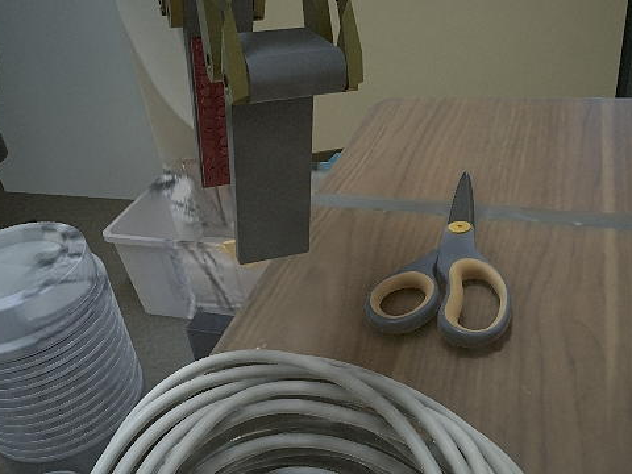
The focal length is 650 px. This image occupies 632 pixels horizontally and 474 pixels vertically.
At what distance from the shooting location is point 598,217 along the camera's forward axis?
45.5 cm

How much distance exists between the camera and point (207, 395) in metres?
0.255

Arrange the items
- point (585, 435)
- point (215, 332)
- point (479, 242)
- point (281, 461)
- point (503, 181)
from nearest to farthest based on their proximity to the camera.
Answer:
point (281, 461) < point (585, 435) < point (479, 242) < point (503, 181) < point (215, 332)

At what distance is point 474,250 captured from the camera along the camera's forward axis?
41.7 centimetres

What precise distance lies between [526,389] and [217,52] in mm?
250

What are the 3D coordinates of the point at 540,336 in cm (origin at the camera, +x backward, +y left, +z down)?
(-36.6, -12.5, 5.5)

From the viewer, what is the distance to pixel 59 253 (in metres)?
1.029

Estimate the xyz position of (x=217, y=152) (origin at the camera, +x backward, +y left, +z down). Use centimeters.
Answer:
(-24.4, 3.7, -3.2)

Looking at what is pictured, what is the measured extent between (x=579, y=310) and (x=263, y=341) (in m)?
0.184

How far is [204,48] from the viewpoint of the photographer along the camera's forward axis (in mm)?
170

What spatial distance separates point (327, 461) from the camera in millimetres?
278

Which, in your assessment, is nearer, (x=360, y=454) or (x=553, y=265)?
(x=360, y=454)

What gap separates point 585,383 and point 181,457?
0.209 meters

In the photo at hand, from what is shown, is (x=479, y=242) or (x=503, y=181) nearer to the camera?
(x=479, y=242)

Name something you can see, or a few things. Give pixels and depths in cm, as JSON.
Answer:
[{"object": "light grey ribbed cylinder", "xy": [59, 358], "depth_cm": 95.5}, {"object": "white coiled cable", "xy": [316, 386], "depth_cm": 25.2}, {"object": "grey scissors", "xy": [452, 256], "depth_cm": 41.6}]

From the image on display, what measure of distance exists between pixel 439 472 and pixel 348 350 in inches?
6.24

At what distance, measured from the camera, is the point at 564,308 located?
0.383 m

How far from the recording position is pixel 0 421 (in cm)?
99.3
